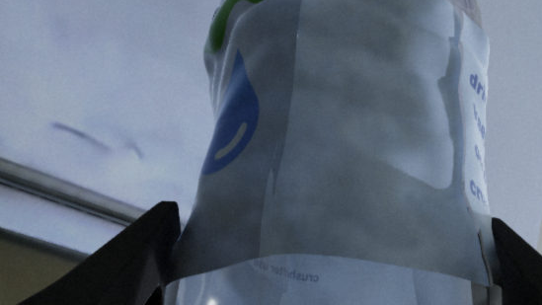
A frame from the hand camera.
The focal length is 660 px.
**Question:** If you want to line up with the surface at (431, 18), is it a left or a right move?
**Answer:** Right.

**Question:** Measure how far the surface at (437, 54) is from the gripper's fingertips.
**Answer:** 38 mm.

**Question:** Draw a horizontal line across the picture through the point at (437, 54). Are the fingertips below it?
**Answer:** Yes.

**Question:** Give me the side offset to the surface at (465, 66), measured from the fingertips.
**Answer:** 24 mm to the right.

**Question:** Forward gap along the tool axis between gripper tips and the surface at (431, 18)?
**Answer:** 21 mm.

